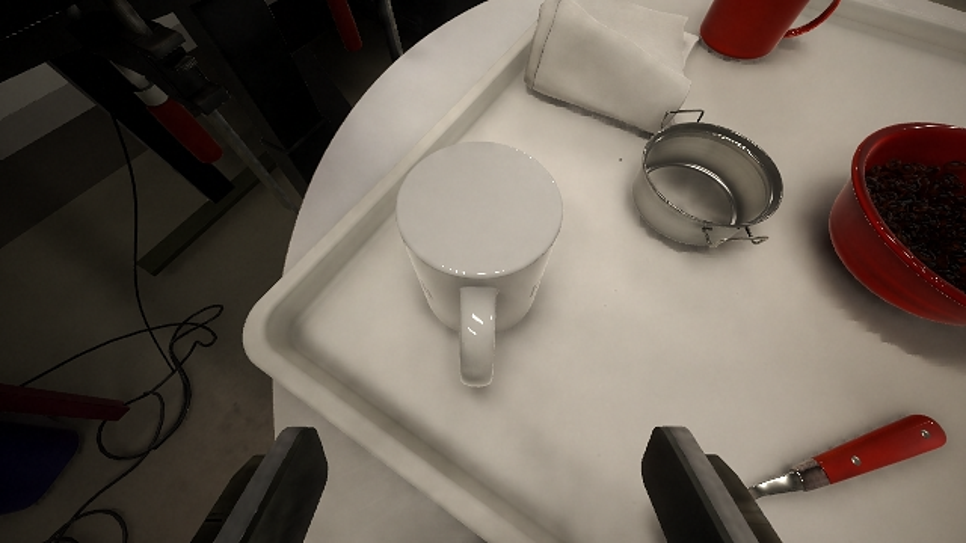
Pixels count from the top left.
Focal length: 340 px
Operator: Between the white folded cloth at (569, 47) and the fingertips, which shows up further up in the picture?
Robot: the white folded cloth at (569, 47)
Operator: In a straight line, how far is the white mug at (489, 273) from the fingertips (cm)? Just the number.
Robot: 6.1
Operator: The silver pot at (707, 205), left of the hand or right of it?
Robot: right
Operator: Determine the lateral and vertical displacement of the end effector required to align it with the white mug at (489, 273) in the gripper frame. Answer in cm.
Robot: 0.2 to the right; 1.2 up
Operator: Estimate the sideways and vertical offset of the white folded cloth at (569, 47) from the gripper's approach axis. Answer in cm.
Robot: 7.4 to the right; 11.3 up
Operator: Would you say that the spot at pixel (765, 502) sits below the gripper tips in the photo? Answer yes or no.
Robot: yes
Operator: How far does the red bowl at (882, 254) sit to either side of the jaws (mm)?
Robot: 253 to the right
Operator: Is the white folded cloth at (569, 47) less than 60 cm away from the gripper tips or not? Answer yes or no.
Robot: yes
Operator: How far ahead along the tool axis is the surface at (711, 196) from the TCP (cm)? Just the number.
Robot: 21.1
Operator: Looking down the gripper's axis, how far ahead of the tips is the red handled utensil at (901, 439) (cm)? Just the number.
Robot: 5.8
